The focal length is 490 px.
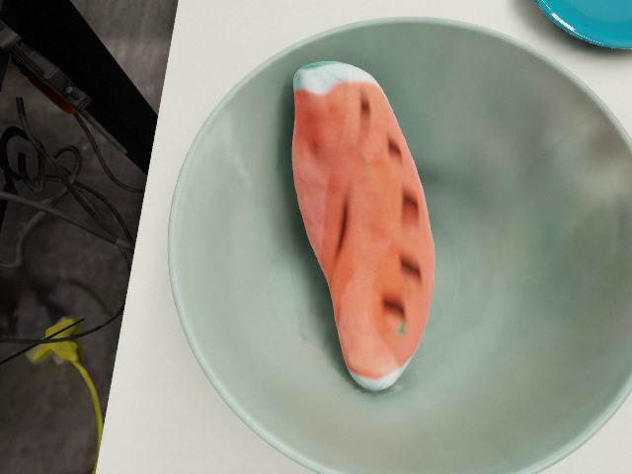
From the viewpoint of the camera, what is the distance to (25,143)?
1.139 meters

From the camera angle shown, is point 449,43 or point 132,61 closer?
point 449,43

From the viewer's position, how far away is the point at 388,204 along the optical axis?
18.8 centimetres

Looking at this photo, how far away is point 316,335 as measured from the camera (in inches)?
8.98

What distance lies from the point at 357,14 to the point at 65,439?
3.352ft

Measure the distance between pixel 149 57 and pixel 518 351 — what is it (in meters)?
1.196

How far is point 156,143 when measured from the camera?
274mm

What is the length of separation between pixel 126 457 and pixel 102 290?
35.07 inches

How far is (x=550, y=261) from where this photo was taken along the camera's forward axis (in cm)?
20.4

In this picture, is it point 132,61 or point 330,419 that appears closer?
point 330,419

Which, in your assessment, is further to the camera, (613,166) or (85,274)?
(85,274)

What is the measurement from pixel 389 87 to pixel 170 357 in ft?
0.550

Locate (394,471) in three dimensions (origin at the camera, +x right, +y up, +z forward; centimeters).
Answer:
(2.5, -7.4, 15.4)

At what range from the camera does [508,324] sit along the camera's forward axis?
0.213 m

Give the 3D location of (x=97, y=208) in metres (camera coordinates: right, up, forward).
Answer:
(-0.323, 0.042, 0.716)

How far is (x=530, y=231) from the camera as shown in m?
0.214

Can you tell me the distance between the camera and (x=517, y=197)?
21.7 centimetres
